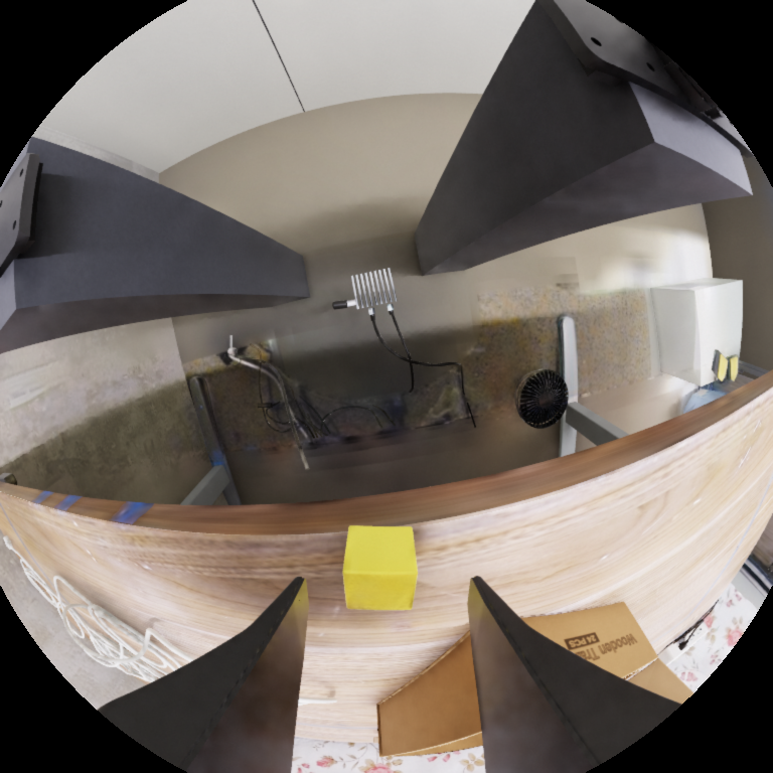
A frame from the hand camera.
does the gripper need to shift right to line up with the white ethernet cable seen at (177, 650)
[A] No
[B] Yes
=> A
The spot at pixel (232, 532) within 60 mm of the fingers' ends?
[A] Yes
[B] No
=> B
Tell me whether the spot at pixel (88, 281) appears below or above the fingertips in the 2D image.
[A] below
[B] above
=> B
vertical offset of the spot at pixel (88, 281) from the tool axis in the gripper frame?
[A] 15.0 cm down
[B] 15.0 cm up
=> B
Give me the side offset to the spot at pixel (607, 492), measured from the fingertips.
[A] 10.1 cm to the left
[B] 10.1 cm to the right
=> B
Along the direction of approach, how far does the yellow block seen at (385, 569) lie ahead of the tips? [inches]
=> 0.3 in
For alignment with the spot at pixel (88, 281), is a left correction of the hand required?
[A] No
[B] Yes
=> B
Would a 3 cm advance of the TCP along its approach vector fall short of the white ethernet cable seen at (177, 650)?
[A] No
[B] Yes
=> B
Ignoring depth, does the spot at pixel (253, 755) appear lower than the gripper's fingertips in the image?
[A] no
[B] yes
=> B
